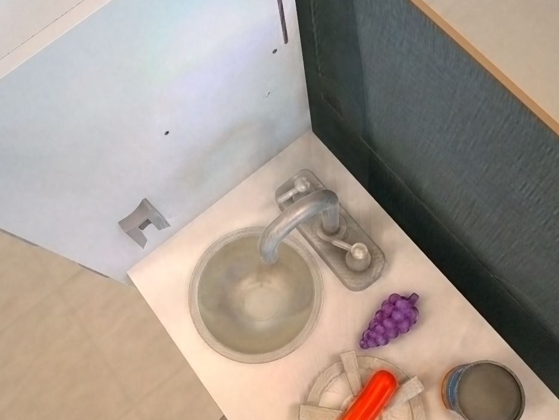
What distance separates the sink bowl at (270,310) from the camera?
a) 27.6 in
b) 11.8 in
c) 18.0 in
a
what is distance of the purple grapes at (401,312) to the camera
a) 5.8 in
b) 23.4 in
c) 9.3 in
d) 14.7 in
b
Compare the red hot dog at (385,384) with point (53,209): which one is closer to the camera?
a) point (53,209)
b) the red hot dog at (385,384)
a
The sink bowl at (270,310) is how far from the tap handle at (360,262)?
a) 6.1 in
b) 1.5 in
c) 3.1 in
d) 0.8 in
a
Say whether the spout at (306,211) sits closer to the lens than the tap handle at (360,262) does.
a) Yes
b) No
a
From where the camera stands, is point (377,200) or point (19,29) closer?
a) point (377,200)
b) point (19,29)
b
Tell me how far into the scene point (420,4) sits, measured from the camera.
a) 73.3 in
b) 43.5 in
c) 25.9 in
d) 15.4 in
d
